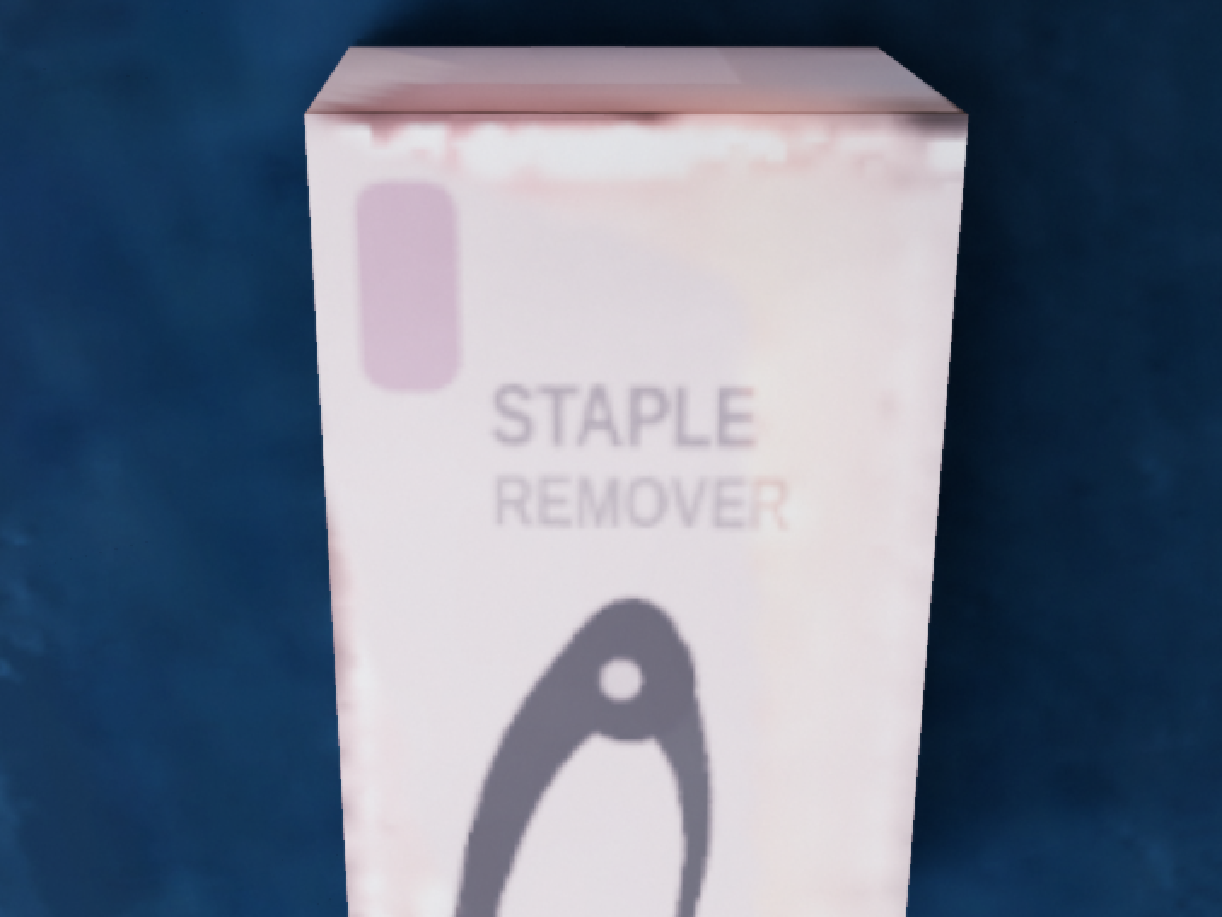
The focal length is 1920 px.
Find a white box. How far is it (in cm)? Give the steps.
Position in the image: (678, 685)
Opposite edges: (331, 594), (929, 598)
Apparent size = √((929 − 331)² + (598 − 594)²) = 598 px
Real size ≈ 6.6 cm
Depth = focal length × real size / apparent size = 1920 × 6.6 / 598 = 21.2 cm
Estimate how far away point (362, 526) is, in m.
0.210
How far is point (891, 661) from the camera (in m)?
0.216
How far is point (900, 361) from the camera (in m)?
0.202
